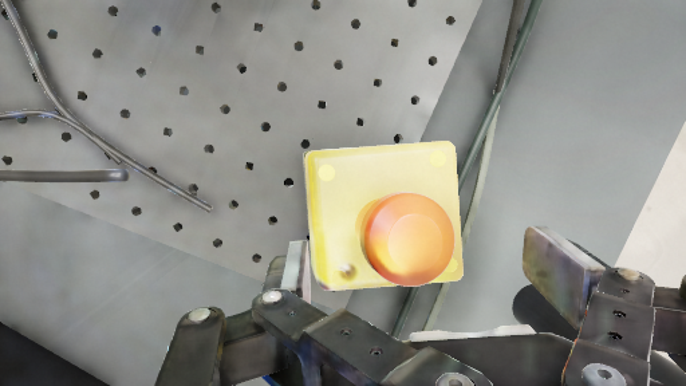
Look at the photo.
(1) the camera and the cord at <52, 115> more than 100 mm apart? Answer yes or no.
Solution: yes
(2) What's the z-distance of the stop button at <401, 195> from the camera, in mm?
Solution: 161 mm
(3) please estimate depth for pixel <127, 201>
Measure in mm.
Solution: 236 mm
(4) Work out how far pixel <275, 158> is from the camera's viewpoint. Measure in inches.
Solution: 9.4 in
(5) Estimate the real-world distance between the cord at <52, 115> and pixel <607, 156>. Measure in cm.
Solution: 33.9 cm
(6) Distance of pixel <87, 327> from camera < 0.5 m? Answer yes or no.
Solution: yes
